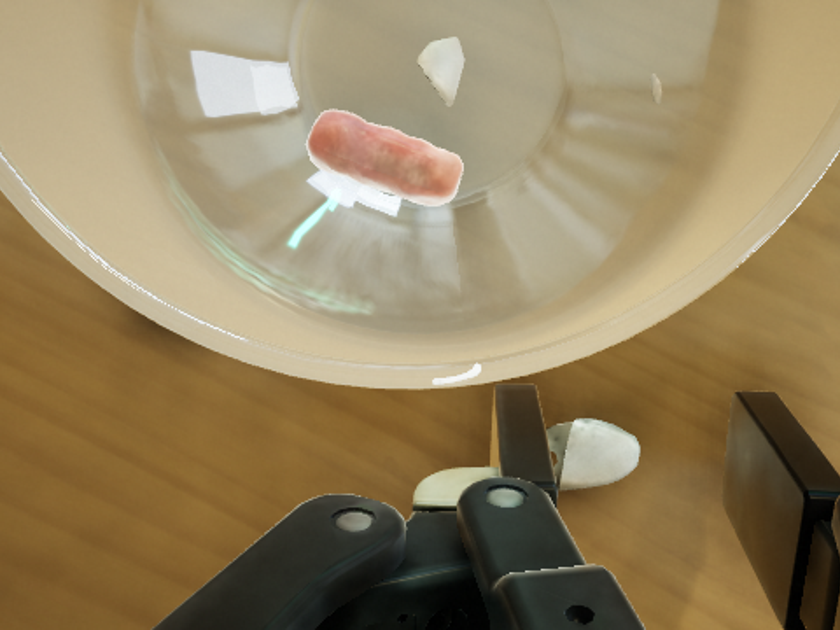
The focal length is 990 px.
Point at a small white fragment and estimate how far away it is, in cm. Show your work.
Position in the image: (606, 447)
Edges: (556, 459), (638, 443)
Size in pixels = √((638 - 556)² + (459 - 443)²) = 84 px
True size ≈ 1.5 cm
Distance = focal length · true size / size in pixels = 990 · 1.5 / 84 = 17.7 cm
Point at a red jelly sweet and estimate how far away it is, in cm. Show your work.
Position in the image: (352, 147)
Edges: (309, 132), (458, 184)
Size in pixels = √((458 - 309)² + (184 - 132)²) = 158 px
True size ≈ 2.5 cm
Distance = focal length · true size / size in pixels = 990 · 2.5 / 158 = 15.7 cm
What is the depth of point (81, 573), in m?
0.18
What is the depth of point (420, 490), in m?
0.13
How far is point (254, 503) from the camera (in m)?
0.18
